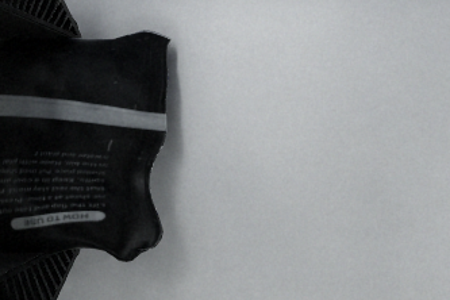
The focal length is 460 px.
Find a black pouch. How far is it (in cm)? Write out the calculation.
Position in the image: (76, 172)
Endpoints: (0, 38), (0, 252)
Size in pixels = 252 - 38 = 214 px
Actual size: about 7.3 cm
Distance = focal length * actual size / size in pixels = 460 * 7.3 / 214 = 15.7 cm
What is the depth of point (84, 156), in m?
0.157
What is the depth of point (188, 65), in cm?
19.4
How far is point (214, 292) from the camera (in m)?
0.191
